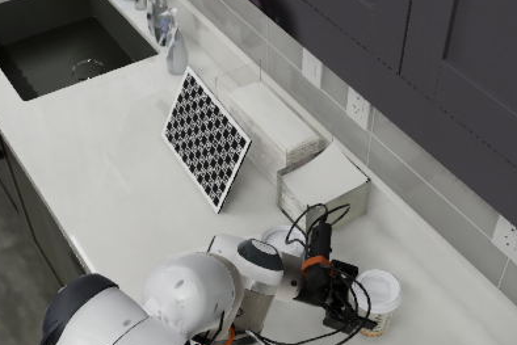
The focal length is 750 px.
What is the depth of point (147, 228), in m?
1.661
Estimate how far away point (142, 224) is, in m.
1.669
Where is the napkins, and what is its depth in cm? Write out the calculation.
Position in the image: (323, 188)
Edges: (299, 199), (350, 161)
Size in the image = √((350 − 299)² + (199 − 161)²) = 64 px
Real size ≈ 14.6 cm
Distance = focal length × real size ÷ size in the image = 750 × 14.6 ÷ 64 = 171.1 cm
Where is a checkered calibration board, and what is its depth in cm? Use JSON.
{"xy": [207, 141], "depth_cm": 171.9}
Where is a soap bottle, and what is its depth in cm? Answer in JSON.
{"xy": [176, 58], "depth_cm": 200.8}
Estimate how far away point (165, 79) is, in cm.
203.9
